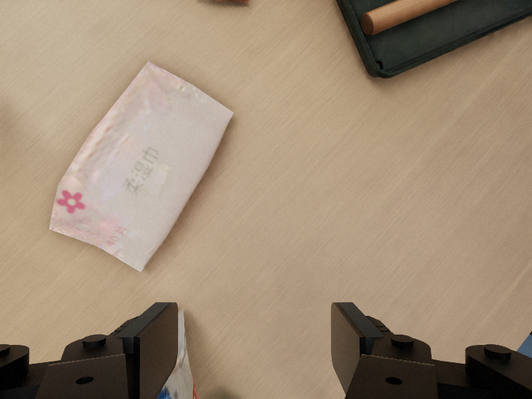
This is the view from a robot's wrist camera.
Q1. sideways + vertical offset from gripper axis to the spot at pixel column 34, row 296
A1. 21.1 centimetres left, 4.1 centimetres down

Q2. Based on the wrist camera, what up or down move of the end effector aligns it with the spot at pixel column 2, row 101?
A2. 14.0 centimetres up

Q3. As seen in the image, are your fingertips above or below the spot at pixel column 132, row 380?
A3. above

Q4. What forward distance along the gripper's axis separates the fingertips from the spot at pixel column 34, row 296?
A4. 21.6 centimetres

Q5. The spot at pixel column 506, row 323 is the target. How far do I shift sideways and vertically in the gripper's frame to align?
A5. 28.3 centimetres right, 9.2 centimetres down

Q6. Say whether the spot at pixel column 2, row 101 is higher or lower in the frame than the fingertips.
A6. higher

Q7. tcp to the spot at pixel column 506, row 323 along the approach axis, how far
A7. 30.0 centimetres

